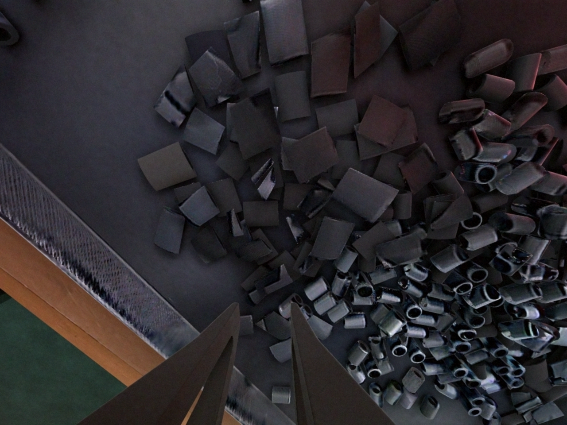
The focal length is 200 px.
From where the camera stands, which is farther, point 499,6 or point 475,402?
point 475,402

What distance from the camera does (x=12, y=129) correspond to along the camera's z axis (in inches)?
5.37

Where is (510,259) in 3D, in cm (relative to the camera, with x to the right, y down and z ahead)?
(15.2, 3.1, 13.2)

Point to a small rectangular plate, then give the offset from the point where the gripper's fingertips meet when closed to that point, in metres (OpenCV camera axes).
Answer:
(309, 201), offset (0.029, -0.061, 0.037)

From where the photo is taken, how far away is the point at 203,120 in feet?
0.426

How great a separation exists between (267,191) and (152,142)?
88 mm

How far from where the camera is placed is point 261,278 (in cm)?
15.7

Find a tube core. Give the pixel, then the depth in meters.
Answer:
[474, 60], 0.120 meters

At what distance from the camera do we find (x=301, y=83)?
4.86 inches

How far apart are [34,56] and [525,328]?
0.398 metres

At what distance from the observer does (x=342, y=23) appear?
4.64 inches

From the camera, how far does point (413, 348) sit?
17.4cm

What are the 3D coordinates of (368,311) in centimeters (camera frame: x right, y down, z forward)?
(7.8, 9.1, 18.0)

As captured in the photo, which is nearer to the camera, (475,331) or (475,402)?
(475,331)

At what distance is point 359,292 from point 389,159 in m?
0.101

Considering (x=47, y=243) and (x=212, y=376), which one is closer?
(x=212, y=376)

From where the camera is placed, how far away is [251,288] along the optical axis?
164 mm

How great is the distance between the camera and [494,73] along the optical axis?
0.410 ft

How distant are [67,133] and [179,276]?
0.130 metres

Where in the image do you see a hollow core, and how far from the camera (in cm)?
[429,411], 20.3 cm
